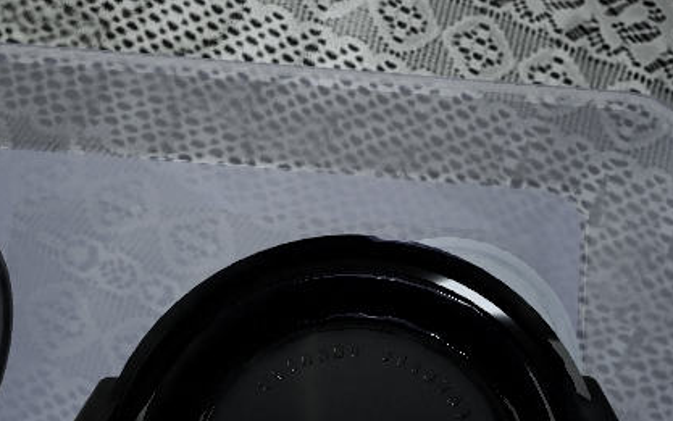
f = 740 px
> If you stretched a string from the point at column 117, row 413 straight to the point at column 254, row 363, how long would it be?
30 millimetres
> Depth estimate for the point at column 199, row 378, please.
145 millimetres
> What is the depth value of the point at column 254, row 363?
148 millimetres
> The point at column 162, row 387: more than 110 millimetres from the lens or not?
yes
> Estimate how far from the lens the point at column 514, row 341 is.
139 millimetres
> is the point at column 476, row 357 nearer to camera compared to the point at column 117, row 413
no
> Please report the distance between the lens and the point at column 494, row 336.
141 millimetres
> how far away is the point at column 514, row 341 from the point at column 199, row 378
61 millimetres
